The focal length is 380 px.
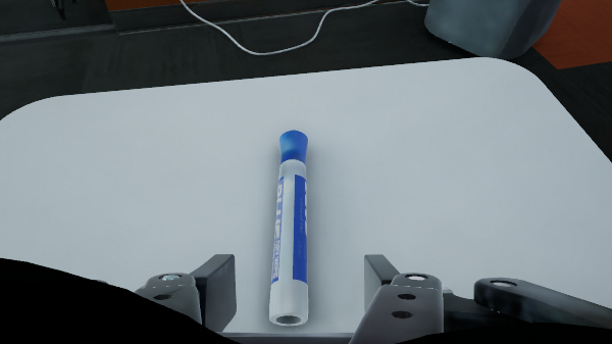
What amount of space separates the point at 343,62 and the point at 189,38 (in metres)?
0.626

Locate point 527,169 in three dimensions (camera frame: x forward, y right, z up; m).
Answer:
(0.243, 0.145, 0.001)

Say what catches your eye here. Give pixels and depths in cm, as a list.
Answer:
- blue marker (289, 190): 21.2 cm

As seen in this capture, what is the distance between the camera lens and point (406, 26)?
156.3 cm

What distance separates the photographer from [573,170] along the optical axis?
0.796ft

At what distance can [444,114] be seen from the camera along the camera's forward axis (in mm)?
278

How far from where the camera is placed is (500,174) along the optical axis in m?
0.241

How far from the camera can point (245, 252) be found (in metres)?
0.207

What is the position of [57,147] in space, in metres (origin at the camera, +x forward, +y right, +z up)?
(0.259, -0.168, 0.017)

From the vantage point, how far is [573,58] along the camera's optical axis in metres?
1.406

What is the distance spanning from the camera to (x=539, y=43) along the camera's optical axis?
147.4 centimetres

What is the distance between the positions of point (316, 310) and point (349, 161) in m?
0.100

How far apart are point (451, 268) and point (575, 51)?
1652mm

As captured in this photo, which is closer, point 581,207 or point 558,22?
point 581,207

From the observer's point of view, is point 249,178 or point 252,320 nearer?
point 252,320

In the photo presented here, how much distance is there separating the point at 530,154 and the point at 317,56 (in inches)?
49.21

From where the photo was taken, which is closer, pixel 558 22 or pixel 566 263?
pixel 566 263

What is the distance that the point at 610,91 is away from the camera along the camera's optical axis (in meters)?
1.281
